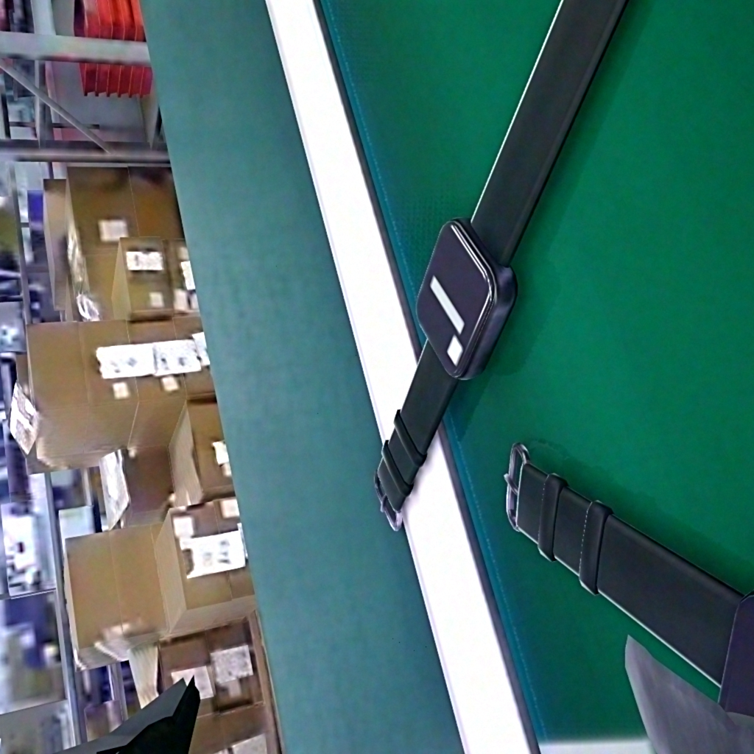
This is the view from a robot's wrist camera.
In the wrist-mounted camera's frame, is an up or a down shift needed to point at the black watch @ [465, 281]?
up
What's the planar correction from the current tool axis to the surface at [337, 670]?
left 2.4 cm and down 14.1 cm
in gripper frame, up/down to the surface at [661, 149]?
up 7.7 cm
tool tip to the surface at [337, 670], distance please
31.6 cm
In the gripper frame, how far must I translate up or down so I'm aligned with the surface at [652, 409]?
up 1.9 cm
